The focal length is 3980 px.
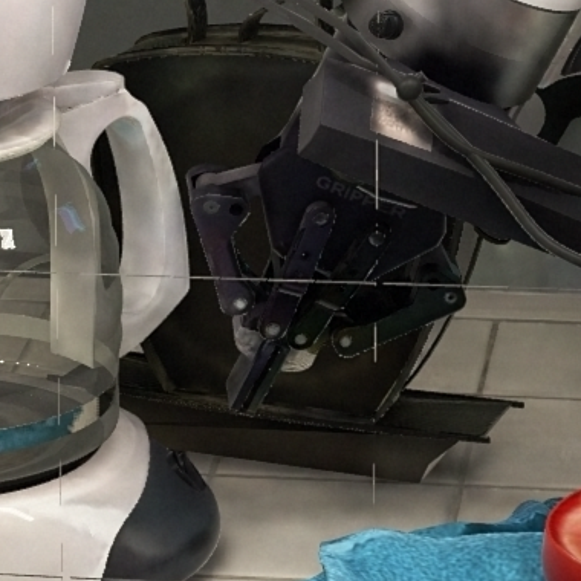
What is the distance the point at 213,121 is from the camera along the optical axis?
174.0cm

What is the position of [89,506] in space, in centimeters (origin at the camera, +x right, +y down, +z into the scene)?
(-8.1, 8.8, 161.3)

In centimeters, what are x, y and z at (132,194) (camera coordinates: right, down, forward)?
(-6.8, -4.1, 171.2)

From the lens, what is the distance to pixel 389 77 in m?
1.504

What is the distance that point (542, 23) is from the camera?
5.095 ft

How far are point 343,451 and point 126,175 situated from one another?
163 millimetres

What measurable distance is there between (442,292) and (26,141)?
18.5cm

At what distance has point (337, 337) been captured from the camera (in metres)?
1.646

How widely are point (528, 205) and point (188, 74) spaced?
261mm

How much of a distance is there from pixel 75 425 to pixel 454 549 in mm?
162

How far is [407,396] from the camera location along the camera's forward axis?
179.2cm

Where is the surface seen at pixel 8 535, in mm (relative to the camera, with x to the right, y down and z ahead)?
(-113, 98, 1592)

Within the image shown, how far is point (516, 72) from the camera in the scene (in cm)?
156.3

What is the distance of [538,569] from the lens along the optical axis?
1586mm

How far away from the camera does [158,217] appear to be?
5.596 ft

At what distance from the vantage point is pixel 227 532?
5.601 ft
